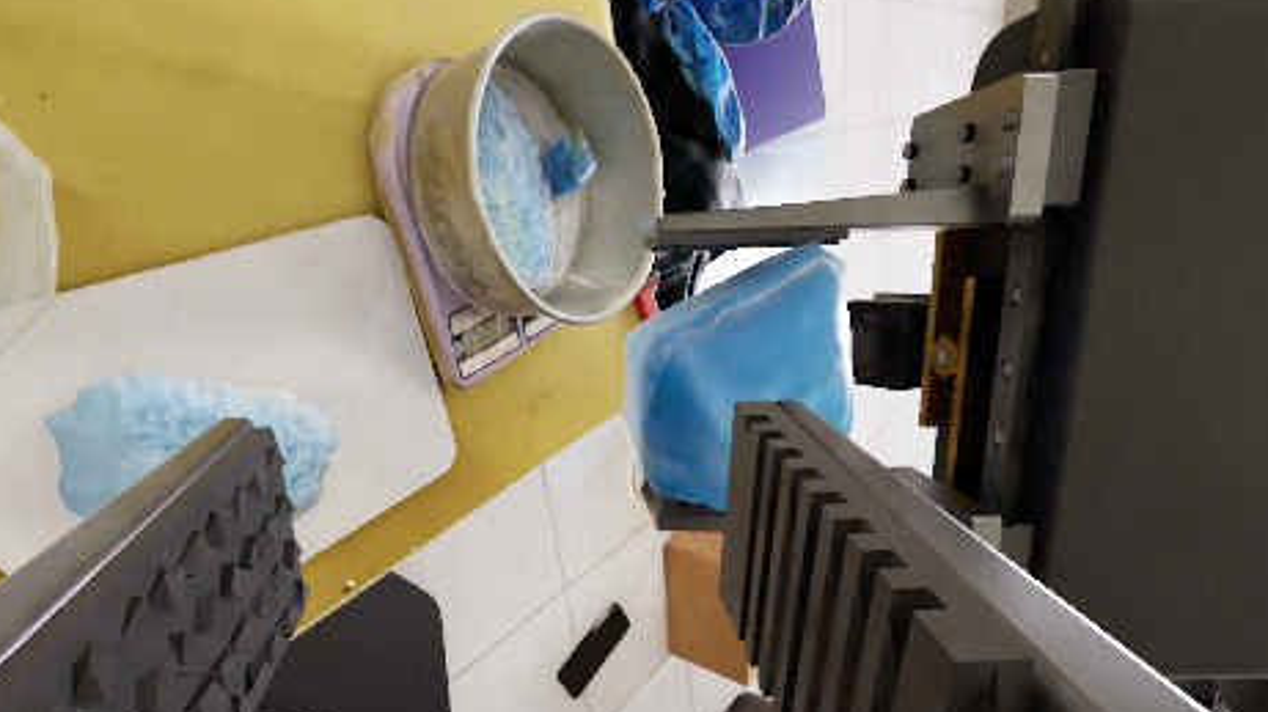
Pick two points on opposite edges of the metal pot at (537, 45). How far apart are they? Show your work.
Actual span ≈ 18.2 cm
Edges: (537, 8), (537, 315)
Span in pixels = 315 - 8 = 307 px
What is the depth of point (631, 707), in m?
1.221
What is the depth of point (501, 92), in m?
0.468
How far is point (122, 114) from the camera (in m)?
0.338
